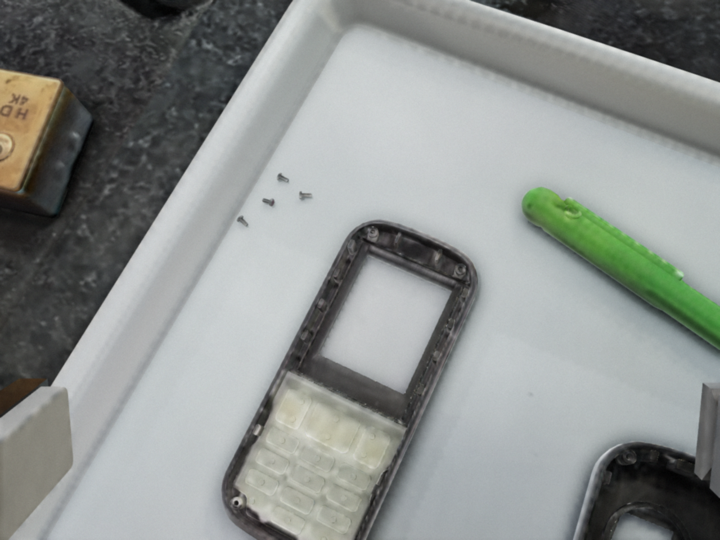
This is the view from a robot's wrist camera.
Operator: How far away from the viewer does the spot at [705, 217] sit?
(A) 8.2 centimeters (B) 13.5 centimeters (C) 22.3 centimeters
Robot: C
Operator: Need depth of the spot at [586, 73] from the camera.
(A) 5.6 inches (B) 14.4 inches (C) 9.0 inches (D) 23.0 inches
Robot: C
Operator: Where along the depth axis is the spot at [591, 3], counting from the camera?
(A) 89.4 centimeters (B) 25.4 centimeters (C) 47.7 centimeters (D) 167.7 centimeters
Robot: B
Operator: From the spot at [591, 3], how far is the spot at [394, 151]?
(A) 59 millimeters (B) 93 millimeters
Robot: B
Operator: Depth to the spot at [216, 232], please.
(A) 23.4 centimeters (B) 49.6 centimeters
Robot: A
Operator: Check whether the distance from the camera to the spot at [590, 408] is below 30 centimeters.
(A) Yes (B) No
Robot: A
